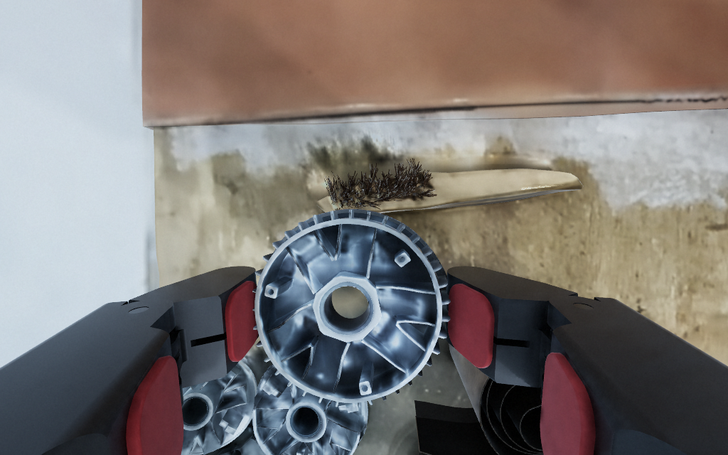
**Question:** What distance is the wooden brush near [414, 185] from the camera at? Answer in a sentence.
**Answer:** The depth of the wooden brush near [414, 185] is 23.0cm.

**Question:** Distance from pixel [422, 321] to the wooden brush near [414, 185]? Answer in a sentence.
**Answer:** Going straight from the wooden brush near [414, 185] to pixel [422, 321] covers 11.7cm.

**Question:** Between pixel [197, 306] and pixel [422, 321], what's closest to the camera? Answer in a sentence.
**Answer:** Looking at pixel [197, 306] and pixel [422, 321], the camera sits closer to pixel [197, 306].

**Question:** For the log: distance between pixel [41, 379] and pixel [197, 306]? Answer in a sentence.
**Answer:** Measured point to point, pixel [41, 379] and pixel [197, 306] are 5.3cm apart.

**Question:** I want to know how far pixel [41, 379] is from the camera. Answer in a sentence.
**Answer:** Measured from the camera, pixel [41, 379] is 6.7cm away.

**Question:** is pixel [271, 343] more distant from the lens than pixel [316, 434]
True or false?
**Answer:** false

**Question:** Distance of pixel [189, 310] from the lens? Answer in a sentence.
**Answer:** The depth at pixel [189, 310] is 11.8cm.

